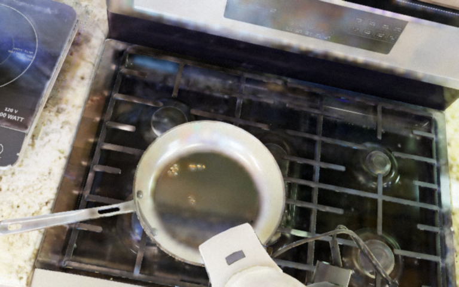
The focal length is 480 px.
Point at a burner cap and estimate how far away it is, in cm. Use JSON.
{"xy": [378, 164], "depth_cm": 101.0}
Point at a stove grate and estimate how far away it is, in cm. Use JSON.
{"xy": [106, 125], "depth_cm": 92.2}
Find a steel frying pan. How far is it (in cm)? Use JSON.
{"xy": [176, 194], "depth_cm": 87.8}
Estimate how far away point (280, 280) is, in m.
0.402
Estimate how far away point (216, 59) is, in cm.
103.8
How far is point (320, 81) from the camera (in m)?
1.059
